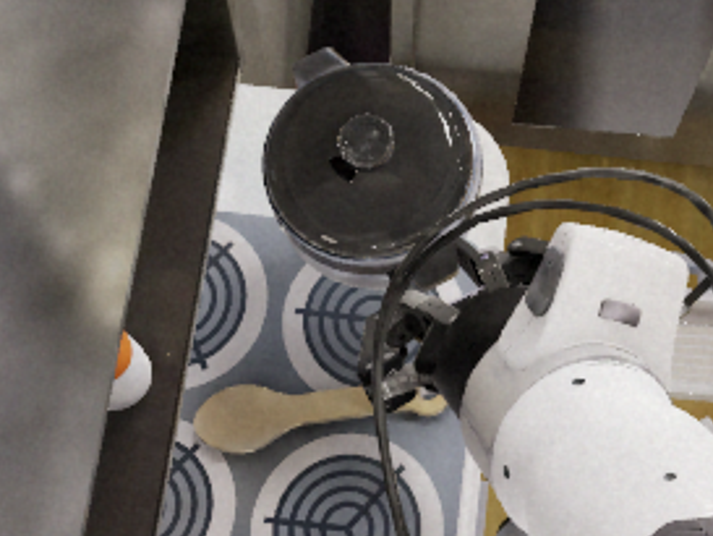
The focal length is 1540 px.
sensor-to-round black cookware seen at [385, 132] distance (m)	0.852
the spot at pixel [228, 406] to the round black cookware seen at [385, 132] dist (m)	0.229
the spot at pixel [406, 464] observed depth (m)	0.979
